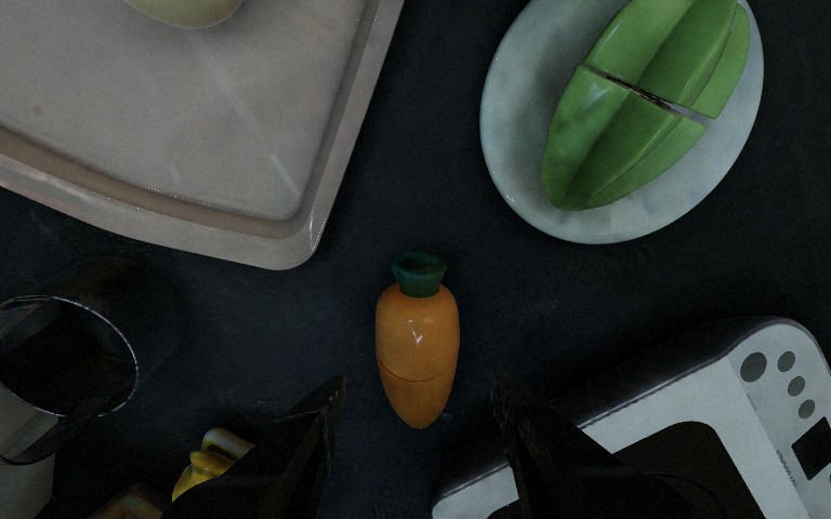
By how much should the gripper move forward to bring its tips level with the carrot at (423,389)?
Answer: Still 0.7 cm.
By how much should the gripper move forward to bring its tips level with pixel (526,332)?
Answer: Looks like 4.1 cm.
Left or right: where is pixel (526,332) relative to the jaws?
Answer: From what I can see, right.
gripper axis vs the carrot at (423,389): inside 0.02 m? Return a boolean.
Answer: True
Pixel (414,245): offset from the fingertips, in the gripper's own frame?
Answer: It's 0.2 cm left, 4.1 cm up and 4.0 cm forward.
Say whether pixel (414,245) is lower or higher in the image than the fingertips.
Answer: Pixel (414,245) is higher in the image.
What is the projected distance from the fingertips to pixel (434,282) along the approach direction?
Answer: That'd be 1.3 cm.
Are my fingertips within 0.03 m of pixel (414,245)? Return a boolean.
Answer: False
